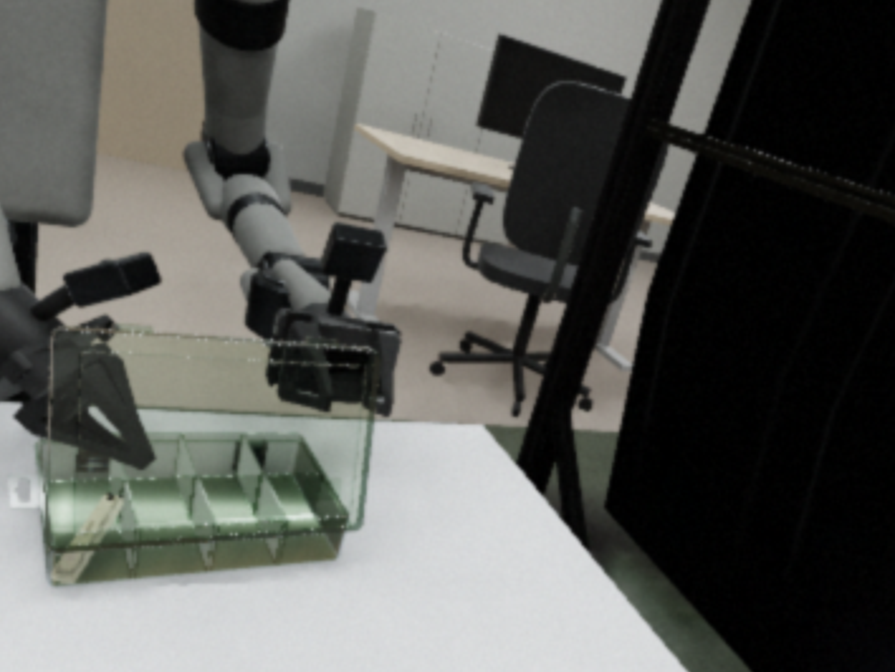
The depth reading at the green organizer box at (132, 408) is 18.4 inches.
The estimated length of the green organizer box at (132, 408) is 9.7 inches.
